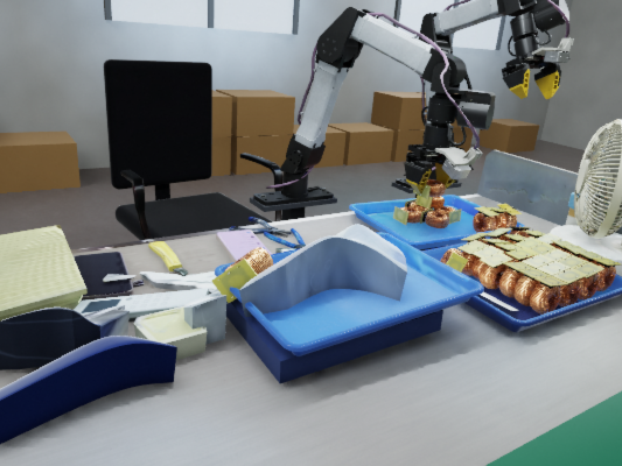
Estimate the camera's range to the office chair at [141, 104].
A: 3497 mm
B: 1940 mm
B
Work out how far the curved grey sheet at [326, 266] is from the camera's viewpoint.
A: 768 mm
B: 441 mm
A
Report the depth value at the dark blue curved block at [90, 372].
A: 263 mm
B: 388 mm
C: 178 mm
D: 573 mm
D
